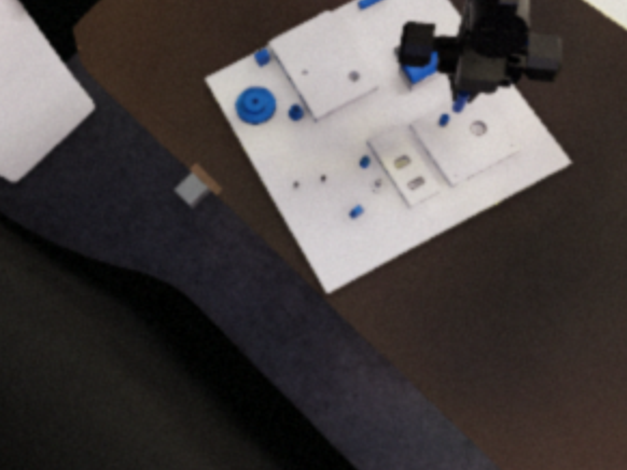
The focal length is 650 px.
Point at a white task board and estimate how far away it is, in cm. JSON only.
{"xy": [399, 203], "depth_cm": 91.8}
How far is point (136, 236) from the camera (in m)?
1.869
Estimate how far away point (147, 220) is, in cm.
187.7
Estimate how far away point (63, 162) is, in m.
1.971
